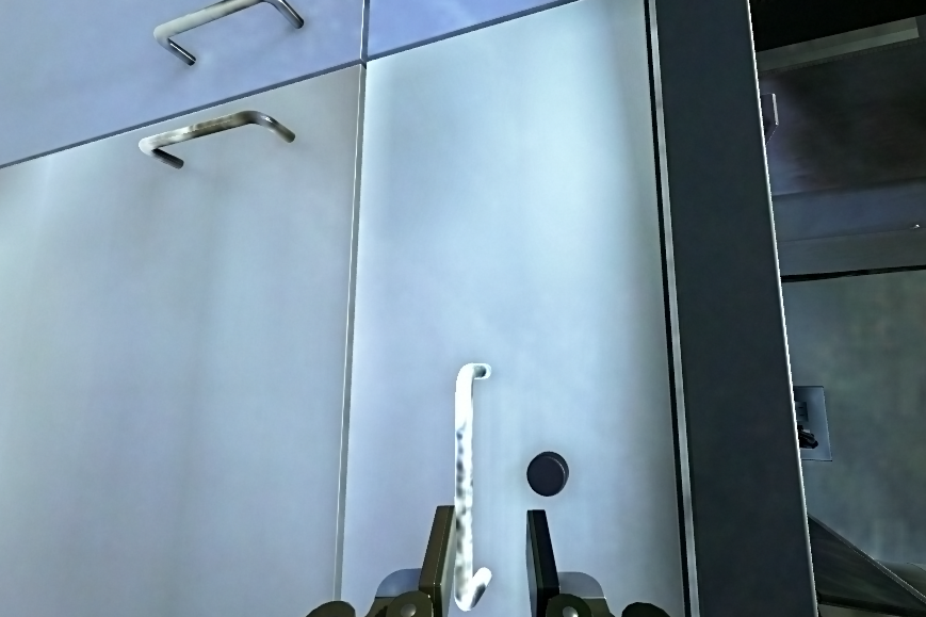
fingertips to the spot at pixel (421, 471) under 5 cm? nope
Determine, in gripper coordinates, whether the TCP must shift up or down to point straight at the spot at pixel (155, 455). down
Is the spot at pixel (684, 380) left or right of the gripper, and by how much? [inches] right by 3.1
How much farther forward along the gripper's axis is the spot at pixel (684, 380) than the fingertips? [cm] 2.1
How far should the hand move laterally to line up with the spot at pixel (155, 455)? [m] left by 0.224
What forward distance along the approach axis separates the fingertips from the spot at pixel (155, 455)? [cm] 10.5
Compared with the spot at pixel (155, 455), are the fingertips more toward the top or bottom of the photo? bottom
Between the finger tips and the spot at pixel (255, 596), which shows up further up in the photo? the finger tips
